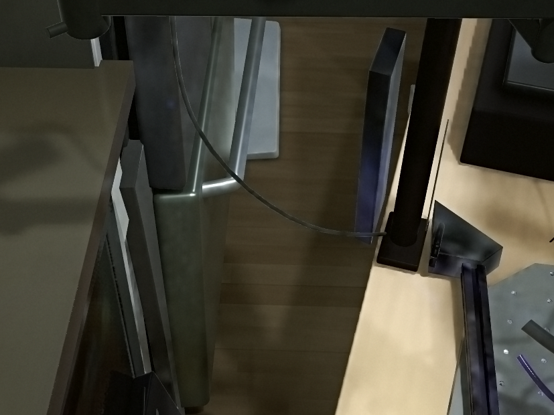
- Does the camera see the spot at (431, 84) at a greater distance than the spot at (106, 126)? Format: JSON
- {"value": false}
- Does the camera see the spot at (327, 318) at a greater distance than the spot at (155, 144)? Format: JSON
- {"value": true}
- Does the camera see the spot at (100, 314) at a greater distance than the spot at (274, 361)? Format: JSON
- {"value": false}
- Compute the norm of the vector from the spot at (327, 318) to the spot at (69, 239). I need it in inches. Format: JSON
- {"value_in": 45.7}
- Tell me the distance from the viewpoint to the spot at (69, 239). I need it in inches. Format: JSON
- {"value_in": 34.3}
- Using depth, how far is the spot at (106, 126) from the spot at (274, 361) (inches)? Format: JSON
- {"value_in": 39.0}
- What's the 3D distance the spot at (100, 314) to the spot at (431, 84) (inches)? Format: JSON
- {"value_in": 20.5}
